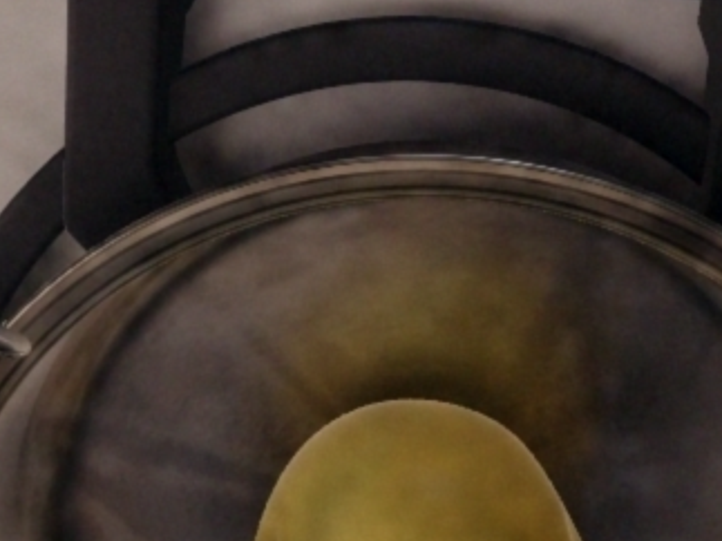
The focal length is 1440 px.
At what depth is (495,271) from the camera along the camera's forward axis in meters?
0.146

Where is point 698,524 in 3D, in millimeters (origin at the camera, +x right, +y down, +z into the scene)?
(36, 27, 153)

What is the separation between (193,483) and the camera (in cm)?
15.5

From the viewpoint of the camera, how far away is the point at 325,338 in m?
0.149

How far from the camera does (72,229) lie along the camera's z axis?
5.82 inches

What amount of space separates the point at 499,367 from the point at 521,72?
3.0 centimetres

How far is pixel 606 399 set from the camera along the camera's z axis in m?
0.149

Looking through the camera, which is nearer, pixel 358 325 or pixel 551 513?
pixel 551 513

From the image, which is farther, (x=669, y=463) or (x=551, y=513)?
(x=669, y=463)

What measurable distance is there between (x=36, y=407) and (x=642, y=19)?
0.077 metres

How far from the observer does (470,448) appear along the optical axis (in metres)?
0.124

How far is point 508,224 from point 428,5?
0.094 ft

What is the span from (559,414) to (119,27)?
59 millimetres

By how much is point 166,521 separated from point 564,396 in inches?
1.78

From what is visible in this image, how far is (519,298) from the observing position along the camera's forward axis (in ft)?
0.480

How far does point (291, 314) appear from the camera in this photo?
14.8 centimetres

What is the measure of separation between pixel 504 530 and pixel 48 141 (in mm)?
75

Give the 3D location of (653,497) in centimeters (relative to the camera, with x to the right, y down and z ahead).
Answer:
(3.1, 2.4, 15.2)

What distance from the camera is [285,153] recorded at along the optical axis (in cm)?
16.3

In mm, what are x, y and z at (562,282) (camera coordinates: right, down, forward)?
(20, 1, 146)

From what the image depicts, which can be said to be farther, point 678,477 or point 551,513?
point 678,477
